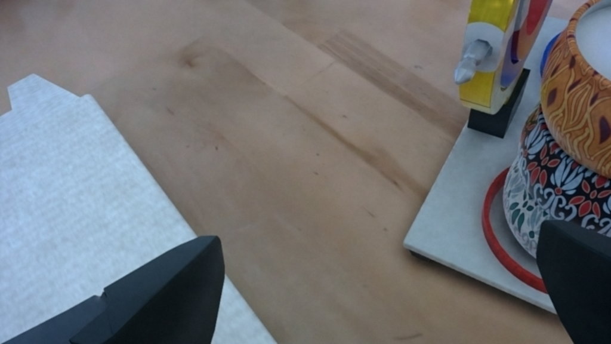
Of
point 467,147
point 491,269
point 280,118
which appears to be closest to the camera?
point 491,269

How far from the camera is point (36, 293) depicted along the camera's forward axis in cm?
18.8

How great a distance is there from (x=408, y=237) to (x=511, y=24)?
10.4 cm

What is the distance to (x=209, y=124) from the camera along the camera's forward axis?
0.306 m

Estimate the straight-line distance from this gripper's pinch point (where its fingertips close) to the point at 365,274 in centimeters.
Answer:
12.7

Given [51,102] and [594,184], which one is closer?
[594,184]

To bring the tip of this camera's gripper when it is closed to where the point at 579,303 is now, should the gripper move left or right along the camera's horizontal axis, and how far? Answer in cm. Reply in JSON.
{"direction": "right", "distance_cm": 3.5}

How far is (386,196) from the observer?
0.257 metres

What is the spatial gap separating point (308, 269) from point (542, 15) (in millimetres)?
158

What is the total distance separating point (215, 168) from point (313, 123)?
0.214 feet

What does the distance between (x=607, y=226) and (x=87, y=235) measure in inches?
7.73

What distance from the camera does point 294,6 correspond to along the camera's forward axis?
1.215 ft

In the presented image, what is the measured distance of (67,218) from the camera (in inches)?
8.20

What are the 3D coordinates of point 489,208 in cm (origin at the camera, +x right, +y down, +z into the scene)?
(8.4, 1.7, 22.1)

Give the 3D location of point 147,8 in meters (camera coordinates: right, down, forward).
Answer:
(-0.130, -0.135, 0.396)

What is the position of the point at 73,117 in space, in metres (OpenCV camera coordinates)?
(-0.119, -0.028, 0.247)

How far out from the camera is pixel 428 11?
0.345m

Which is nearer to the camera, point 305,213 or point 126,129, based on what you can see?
point 305,213

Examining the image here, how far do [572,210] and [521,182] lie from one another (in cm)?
2.9

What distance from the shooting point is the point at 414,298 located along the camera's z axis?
22.1cm

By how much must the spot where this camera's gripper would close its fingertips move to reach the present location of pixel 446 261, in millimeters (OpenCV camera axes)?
(45, 22, 102)

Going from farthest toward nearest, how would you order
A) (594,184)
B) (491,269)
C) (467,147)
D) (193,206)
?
(193,206)
(467,147)
(491,269)
(594,184)

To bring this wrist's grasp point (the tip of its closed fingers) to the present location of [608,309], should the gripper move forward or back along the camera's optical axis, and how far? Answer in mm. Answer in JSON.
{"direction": "back", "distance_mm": 27}

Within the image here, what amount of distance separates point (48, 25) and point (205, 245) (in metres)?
0.384

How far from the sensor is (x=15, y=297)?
0.618 feet

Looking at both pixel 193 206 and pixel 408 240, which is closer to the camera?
pixel 408 240

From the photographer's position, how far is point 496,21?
146 millimetres
